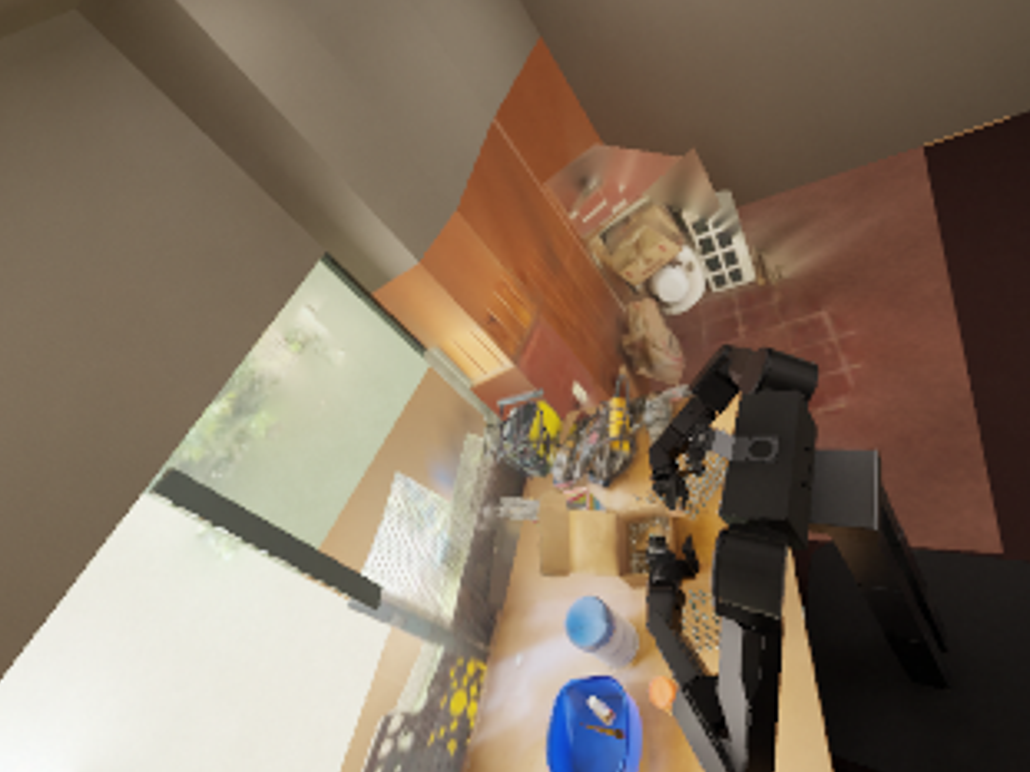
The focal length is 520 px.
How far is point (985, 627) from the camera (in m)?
1.364
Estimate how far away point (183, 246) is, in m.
1.318
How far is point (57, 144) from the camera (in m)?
1.157
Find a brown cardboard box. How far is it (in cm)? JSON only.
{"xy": [561, 548], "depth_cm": 152.6}
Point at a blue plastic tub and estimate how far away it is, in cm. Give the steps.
Location: (577, 757)
Endpoints: (547, 735), (641, 735)
Apparent size = 641 - 547 = 94 px
True size ≈ 23.9 cm
Distance = focal length · true size / apparent size = 520 · 23.9 / 94 = 132.2 cm
